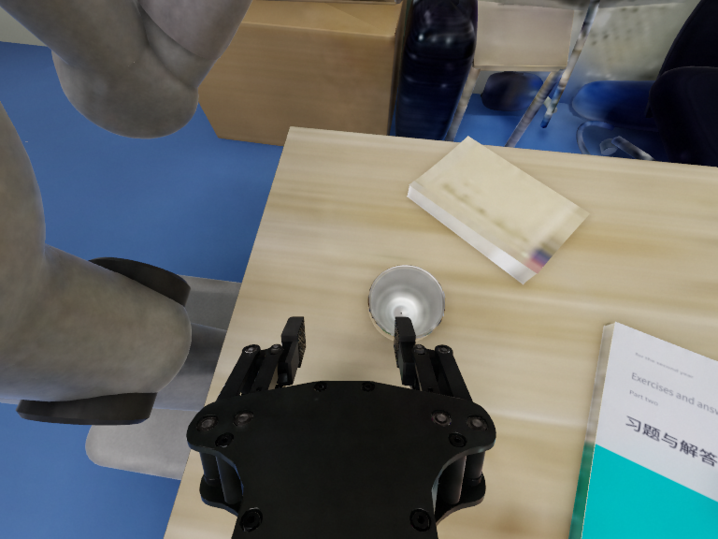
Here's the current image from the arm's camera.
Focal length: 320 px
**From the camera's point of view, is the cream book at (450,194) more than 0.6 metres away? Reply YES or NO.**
NO

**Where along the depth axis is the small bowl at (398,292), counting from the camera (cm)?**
About 37.3 centimetres.

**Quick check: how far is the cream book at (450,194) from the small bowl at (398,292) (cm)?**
About 15.1 centimetres apart.

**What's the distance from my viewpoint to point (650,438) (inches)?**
It's 12.0 inches away.

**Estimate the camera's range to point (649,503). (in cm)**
Roughly 28.6 centimetres from the viewpoint.

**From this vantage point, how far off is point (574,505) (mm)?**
I'd estimate 299 millimetres.

